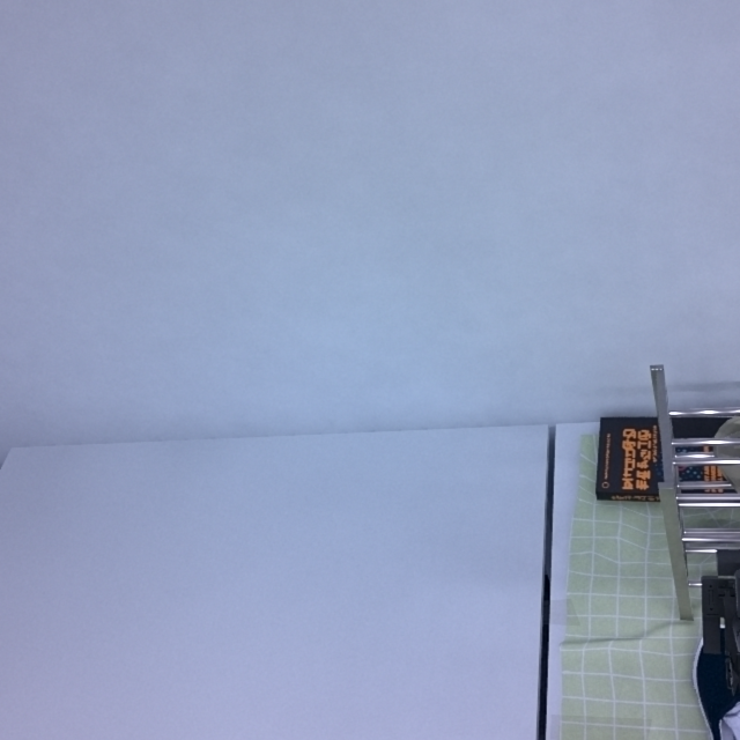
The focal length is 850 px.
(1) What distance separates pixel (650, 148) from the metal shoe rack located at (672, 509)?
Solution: 1.7ft.
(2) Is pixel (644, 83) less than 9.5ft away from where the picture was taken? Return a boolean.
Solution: True
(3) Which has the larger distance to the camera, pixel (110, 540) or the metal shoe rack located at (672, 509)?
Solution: Pixel (110, 540).
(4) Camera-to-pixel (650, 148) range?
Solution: 4.1ft.
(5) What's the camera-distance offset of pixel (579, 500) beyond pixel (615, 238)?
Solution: 0.9ft.
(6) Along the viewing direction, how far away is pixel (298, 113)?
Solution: 4.2ft.
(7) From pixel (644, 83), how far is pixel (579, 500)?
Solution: 2.6ft.
